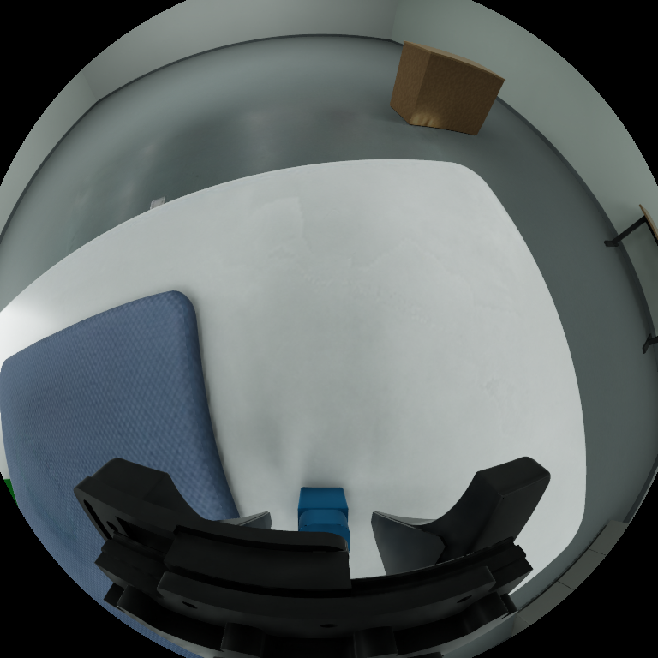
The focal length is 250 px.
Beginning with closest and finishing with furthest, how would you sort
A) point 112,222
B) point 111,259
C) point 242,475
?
point 242,475, point 111,259, point 112,222

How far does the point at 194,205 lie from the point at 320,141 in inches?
62.52

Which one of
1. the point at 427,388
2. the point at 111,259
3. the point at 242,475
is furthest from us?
the point at 111,259

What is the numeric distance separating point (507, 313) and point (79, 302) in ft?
1.622

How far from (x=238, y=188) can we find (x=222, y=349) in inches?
7.32

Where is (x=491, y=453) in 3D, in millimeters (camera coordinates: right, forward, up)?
(148, 171, -113)

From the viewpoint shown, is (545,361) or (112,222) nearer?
(545,361)

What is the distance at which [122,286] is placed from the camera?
0.654ft

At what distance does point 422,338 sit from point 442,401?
0.056 meters

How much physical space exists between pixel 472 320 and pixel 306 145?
66.03 inches

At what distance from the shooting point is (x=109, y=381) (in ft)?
0.494

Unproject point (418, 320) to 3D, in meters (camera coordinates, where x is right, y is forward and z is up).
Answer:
(0.077, 0.203, 0.008)

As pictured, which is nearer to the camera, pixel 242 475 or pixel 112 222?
pixel 242 475

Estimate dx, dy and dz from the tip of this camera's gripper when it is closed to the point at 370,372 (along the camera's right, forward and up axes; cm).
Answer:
(3.7, 6.7, 8.4)

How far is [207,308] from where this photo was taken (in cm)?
19.7

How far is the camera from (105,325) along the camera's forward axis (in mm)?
164

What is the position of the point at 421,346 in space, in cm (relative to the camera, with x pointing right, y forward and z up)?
(7.7, 19.6, -1.5)

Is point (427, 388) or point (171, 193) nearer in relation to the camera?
point (427, 388)

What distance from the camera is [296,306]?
20.1 centimetres

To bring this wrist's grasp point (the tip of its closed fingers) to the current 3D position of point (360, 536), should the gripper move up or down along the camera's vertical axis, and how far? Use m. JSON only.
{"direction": "down", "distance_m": 0.051}

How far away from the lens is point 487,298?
213 mm

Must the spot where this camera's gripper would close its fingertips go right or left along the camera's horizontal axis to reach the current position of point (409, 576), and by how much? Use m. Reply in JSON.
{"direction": "right", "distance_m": 0.018}

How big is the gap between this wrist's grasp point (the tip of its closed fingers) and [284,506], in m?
0.050

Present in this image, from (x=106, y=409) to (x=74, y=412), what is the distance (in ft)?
0.189

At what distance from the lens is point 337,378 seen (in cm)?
18.6

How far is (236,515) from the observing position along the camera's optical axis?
0.470 ft

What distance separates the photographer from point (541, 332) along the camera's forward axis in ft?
0.679
